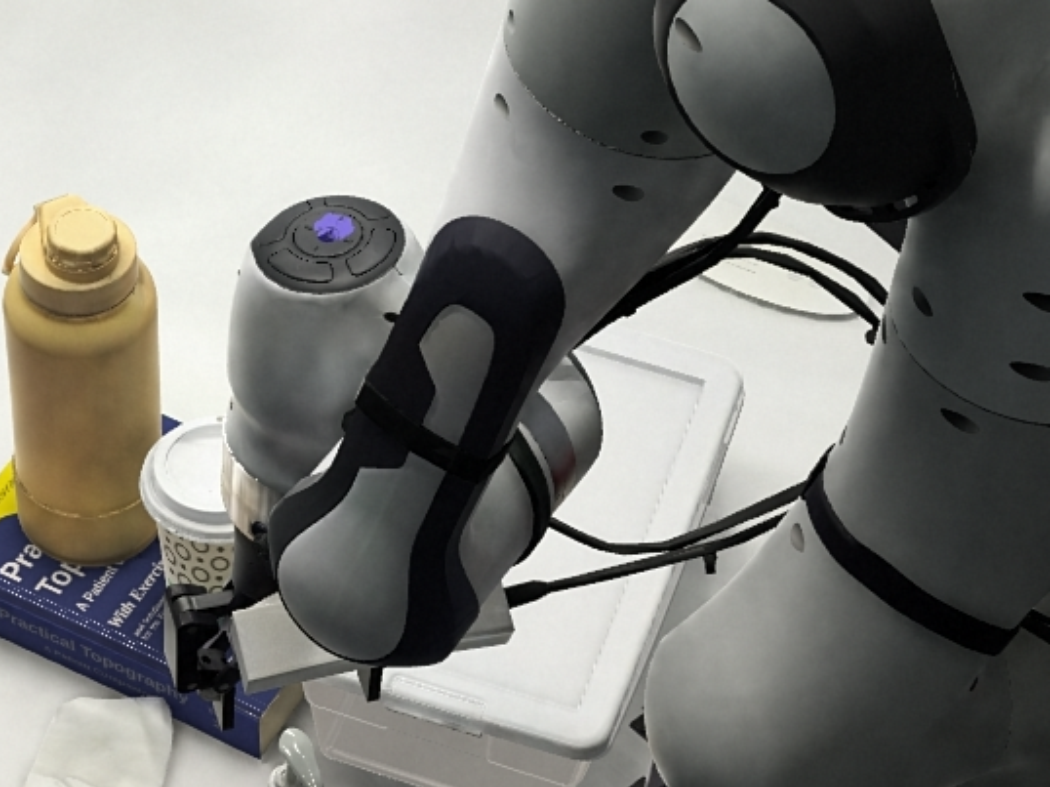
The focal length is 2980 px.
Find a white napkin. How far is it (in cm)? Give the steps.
Position in the image: (121, 733)
Opposite edges: (47, 730), (163, 778)
Span in the image = sqrt((163 - 47)^2 + (778 - 730)^2) = 126 px
True span: about 8.1 cm
Depth = focal length * true span / span in the image = 2980 * 8.1 / 126 = 191.6 cm
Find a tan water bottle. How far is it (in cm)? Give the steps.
Position in the image: (59, 375)
Opposite edges: (11, 416), (161, 409)
Span in the image = sqrt((161 - 11)^2 + (416 - 409)^2) = 150 px
True span: about 9.0 cm
Depth = focal length * true span / span in the image = 2980 * 9.0 / 150 = 178.8 cm
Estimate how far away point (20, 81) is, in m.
2.21
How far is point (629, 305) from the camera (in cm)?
121.9
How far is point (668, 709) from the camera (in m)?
1.19
